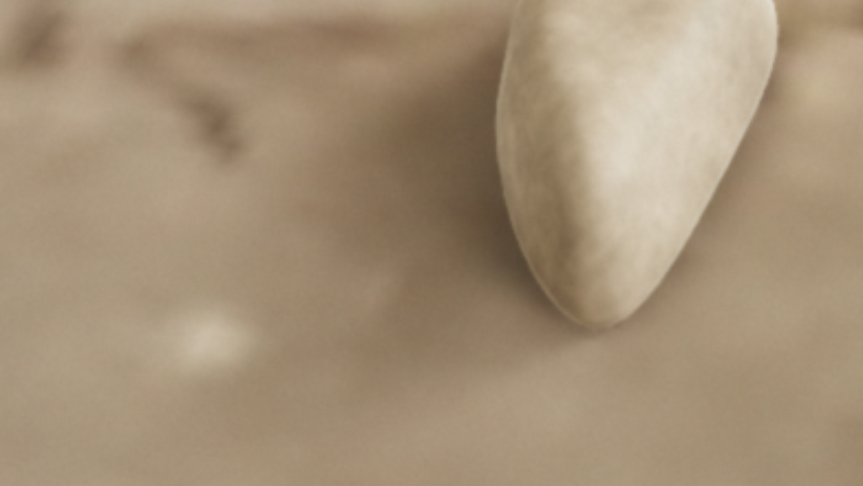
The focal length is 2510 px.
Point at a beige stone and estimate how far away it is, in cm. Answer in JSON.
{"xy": [586, 118], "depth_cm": 25.1}
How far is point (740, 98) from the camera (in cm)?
26.9
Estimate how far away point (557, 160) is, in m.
0.251
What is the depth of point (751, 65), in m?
0.272
